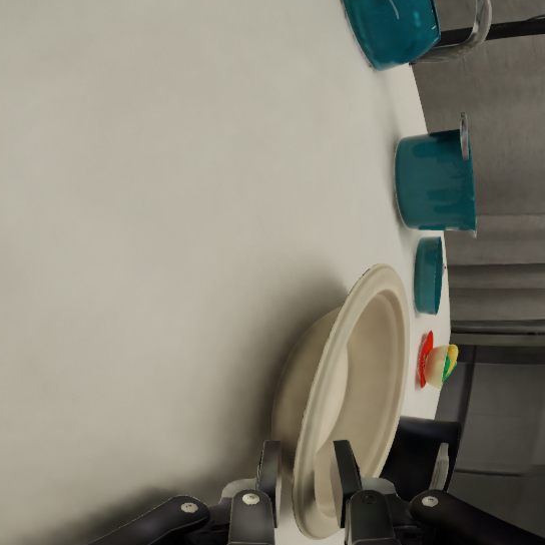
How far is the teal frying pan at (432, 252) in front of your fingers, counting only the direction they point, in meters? around 0.273 m
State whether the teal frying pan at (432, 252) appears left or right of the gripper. right
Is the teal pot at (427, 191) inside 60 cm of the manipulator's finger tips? yes
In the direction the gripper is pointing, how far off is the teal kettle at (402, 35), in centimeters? around 10.0 cm
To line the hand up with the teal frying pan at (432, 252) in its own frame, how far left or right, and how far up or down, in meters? right 0.172 m, up 0.089 m
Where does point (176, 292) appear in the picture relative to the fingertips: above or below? above
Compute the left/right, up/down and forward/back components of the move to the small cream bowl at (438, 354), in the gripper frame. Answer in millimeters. right 222 mm, down 75 mm, forward 346 mm
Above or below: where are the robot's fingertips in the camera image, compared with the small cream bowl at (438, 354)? below
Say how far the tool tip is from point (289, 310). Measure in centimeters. around 7.1 cm
